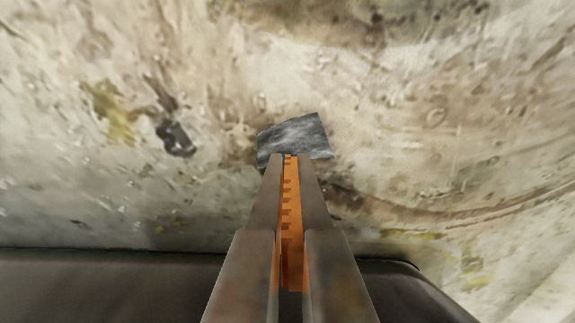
sensor-to-point (425,96) distance: 10.0 cm.
sensor-to-point (132,140) distance: 11.3 cm.
sensor-to-point (348,56) distance: 9.2 cm.
